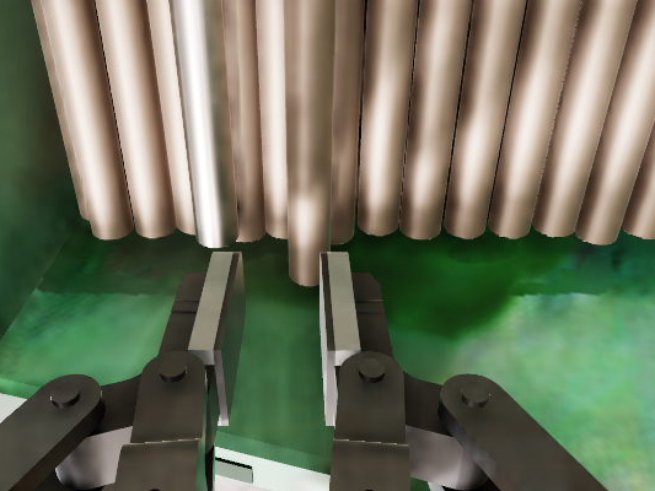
Determine the distance from the metal rod @ (302, 69) to the spot at pixel (112, 257). The distance is about 3.9 inches.
depth check: the metal rod @ (302, 69) beyond the spot at pixel (112, 257)? Write 1 for yes and 0 for no. 0
Camera distance of the spot at pixel (353, 19)? Depth: 6.4 inches.
In three-dimensional space, how far apart are the spot at pixel (524, 312) and the spot at pixel (353, 19)? 3.9 inches
When you look at this photo, can you tell me which of the two, the spot at pixel (524, 312) or the spot at pixel (341, 449), is positioned farther away from the camera that took it? Probably the spot at pixel (524, 312).
Is the gap between the camera and the spot at pixel (494, 36) smaller than 5 inches? Write 1 for yes and 0 for no. 0
Tell me how far into the scene the spot at pixel (237, 406) sits, measured from the camera. 6.8 inches.
Tell me how far into the scene the spot at pixel (1, 220) sits, measured from the camera. Close to 7.3 inches.
